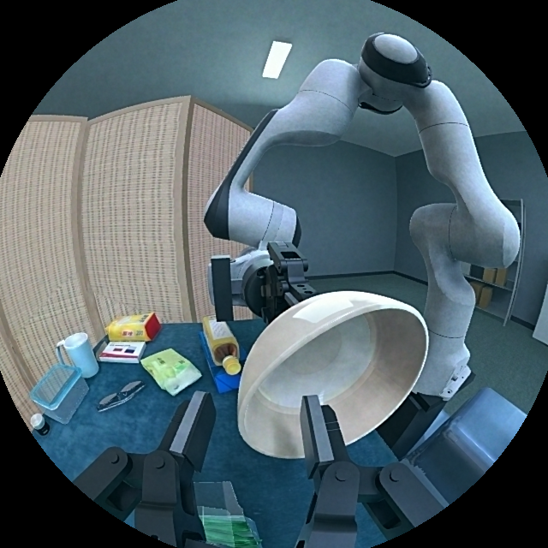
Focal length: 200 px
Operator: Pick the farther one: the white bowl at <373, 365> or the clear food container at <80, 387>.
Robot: clear food container
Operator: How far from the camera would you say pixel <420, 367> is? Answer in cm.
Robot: 9.2
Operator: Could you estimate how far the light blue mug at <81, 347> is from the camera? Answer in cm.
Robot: 29.7
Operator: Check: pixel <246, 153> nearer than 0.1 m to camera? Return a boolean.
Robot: false
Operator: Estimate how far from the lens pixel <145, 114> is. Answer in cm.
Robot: 54.9
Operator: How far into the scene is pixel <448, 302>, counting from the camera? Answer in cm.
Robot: 25.9
